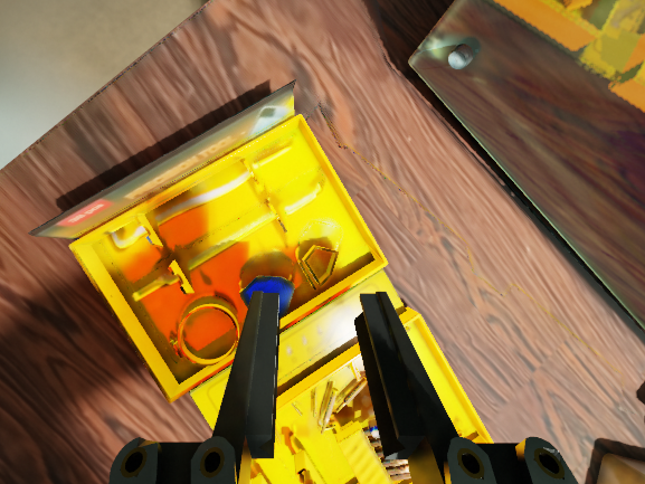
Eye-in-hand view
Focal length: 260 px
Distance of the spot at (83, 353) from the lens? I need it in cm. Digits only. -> 14.7
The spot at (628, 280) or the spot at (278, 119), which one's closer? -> spot at (278, 119)
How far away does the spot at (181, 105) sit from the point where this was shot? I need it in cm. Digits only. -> 15.2
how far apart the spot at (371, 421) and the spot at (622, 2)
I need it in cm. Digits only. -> 21.4
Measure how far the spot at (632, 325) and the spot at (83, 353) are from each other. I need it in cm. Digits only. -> 38.0
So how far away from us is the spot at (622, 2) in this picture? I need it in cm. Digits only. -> 9.6
